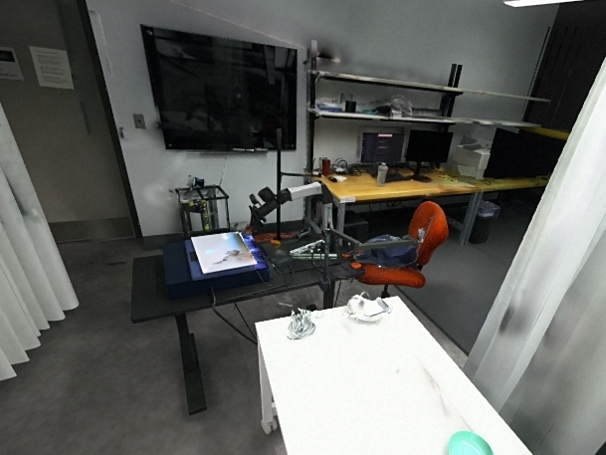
Measured from the camera, the surface at column 223, row 340 is 2.47 m away.
Measured from the camera, the dark blue box near column 174, row 260 is 1.87 m away.
Measured from the camera, the surface at column 341, row 384 is 1.21 m away.
Measured from the camera, the surface at column 290, row 425 is 1.07 m away.
Measured from the camera, the surface at column 552, row 399 is 1.21 m away.
